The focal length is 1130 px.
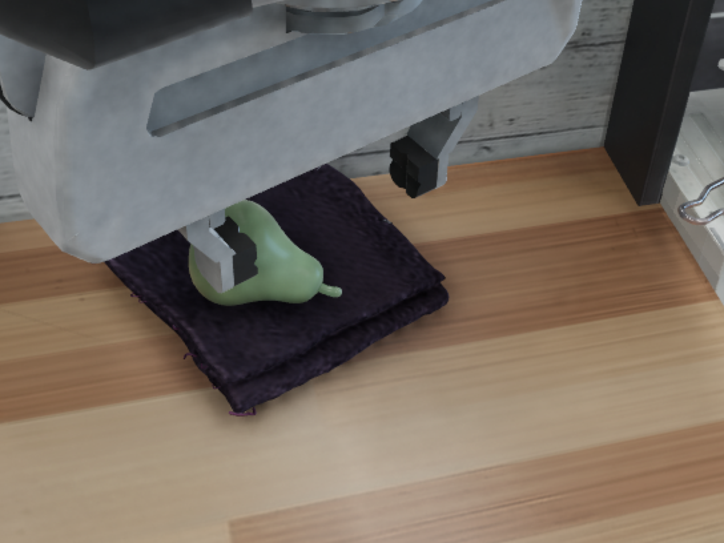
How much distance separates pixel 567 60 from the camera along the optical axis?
0.505 meters

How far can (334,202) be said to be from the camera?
0.495m

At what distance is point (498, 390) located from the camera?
442 mm

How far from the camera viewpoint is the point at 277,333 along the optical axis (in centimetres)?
44.1

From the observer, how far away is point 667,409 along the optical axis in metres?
0.437

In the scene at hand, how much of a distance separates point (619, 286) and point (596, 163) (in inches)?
3.26

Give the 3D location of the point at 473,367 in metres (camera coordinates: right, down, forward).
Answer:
(0.045, 0.038, 0.450)

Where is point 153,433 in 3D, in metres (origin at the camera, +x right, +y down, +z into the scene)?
(-0.075, 0.059, 0.427)

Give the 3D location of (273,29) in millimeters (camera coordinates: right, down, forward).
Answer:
(-25, -69, 320)

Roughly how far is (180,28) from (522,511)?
270mm

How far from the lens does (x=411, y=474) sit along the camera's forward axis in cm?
41.5

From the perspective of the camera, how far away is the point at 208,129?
0.329 metres

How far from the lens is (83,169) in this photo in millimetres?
310

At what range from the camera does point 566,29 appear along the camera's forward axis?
402mm

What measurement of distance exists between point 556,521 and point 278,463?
0.334 feet
